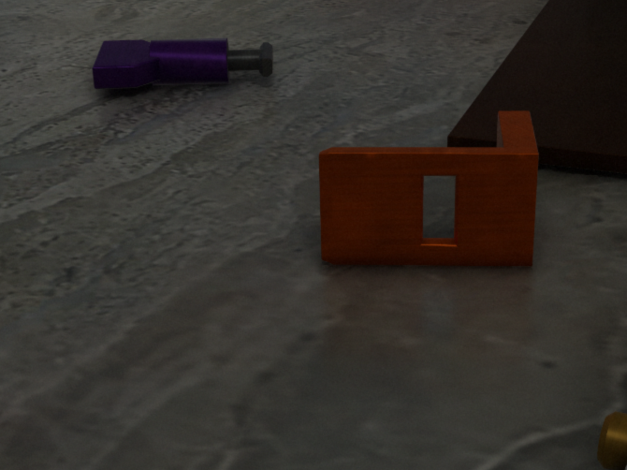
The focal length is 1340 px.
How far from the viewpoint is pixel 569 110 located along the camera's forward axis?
0.40 meters

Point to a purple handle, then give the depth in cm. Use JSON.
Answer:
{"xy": [211, 63], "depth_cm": 44.6}

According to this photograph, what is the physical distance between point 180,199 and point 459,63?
0.14 metres

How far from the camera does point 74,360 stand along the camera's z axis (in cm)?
29.5

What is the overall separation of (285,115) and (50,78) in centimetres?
9.2

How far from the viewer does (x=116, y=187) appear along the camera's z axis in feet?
1.24

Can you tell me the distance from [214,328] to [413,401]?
54mm

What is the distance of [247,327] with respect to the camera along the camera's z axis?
307 millimetres

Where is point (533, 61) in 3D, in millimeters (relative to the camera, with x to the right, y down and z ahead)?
(73, -57, 444)

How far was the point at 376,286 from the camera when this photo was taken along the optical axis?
323 mm

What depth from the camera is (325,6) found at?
0.53 metres

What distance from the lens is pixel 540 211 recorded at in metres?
0.36

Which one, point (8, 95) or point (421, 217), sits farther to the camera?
point (8, 95)

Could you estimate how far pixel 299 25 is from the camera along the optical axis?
1.675 feet

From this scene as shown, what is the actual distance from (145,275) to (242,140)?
0.292 feet

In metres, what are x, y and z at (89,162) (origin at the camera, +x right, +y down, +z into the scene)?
(-0.066, -0.021, 0.396)

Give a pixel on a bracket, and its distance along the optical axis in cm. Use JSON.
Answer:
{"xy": [493, 194], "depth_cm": 32.1}

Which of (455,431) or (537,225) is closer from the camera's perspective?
(455,431)

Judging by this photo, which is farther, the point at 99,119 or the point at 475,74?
the point at 475,74
